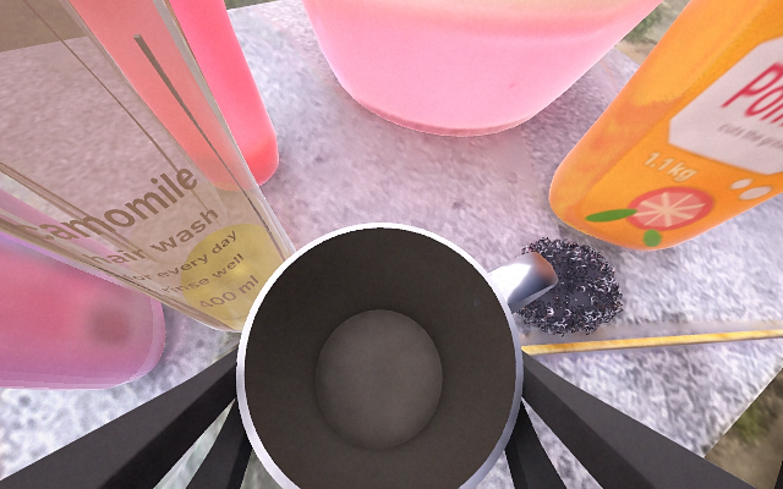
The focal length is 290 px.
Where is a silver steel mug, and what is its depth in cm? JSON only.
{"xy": [393, 367], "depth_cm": 16.6}
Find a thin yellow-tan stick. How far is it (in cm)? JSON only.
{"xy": [593, 347], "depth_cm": 18.8}
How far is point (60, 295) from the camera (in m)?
0.11
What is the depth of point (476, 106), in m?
0.23
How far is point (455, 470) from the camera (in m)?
0.08
